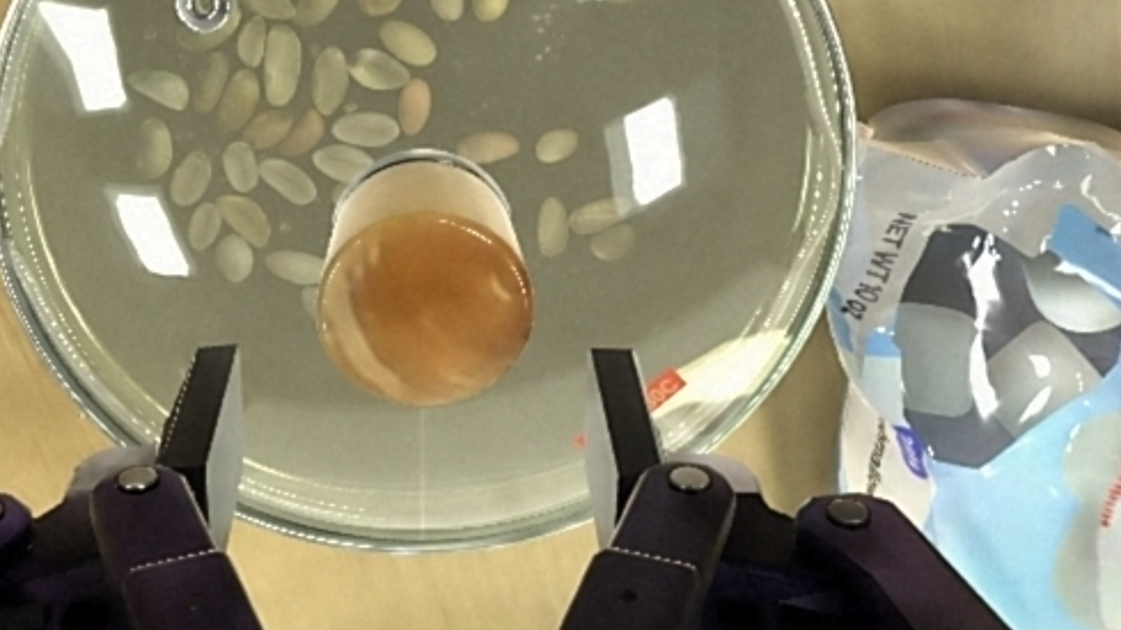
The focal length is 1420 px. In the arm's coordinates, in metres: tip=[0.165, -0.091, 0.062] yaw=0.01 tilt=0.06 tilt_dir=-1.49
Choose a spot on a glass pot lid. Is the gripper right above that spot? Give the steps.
Glass pot lid: at (239, 140)
Where the gripper would land: (414, 353)
Offset right in the image ≈ -0.032 m
Offset up in the image ≈ 0.023 m
Image right, in the arm's axes = (cos(yaw), sin(yaw)) = (cos(0.01), sin(0.01)) = (1.000, 0.010)
Image up, in the arm's axes = (-sin(yaw), cos(yaw)) = (-0.010, 1.000)
Move = offset right * image right + offset up * image up = -0.032 * (1.000, 0.010) + 0.023 * (-0.010, 1.000) = (-0.032, 0.023) m
Target = tip + move = (0.165, -0.091) + (-0.032, 0.023) = (0.133, -0.068) m
Distance to move = sqrt((-0.032)^2 + 0.023^2) = 0.039 m
Lined up (within 0.02 m)? 0.039 >= 0.02, so no
